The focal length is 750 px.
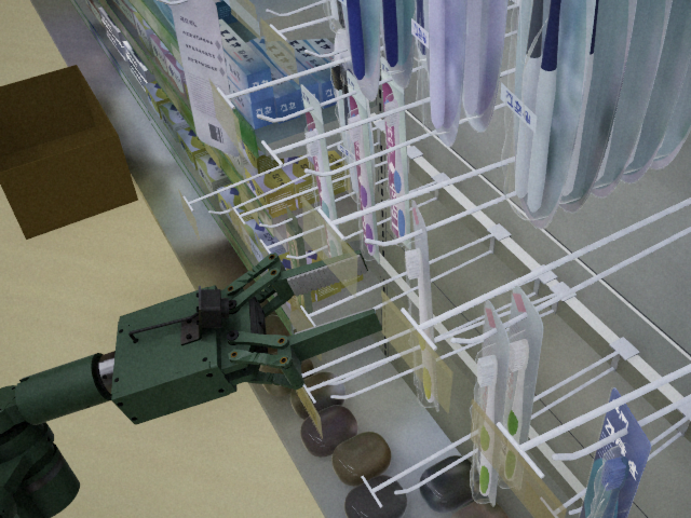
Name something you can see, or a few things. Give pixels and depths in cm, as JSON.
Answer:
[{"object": "lilac single toothbrush pack", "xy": [446, 53], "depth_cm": 47.6}, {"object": "cardboard box", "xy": [73, 169], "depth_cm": 213.1}]

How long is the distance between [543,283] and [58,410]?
575 mm

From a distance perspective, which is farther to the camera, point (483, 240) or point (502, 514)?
point (502, 514)

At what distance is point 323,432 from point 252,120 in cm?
64.1

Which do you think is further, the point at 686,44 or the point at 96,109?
the point at 96,109

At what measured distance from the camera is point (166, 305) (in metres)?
0.661

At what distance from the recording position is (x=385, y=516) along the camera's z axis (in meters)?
1.360

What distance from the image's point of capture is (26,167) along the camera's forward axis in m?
2.056

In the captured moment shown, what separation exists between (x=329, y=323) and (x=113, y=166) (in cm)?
174.9

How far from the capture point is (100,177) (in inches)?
86.12

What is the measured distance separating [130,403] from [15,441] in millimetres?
126

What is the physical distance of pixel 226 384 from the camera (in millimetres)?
614

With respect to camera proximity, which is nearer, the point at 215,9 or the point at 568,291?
the point at 568,291

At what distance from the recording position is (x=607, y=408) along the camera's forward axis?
16.48 inches

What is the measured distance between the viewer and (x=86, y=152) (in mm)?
2118

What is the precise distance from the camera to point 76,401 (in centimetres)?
63.9

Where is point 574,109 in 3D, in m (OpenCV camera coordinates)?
(0.120, -0.078, 0.392)

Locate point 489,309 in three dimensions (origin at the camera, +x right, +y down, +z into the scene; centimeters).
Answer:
(10.0, 3.5, 52.1)
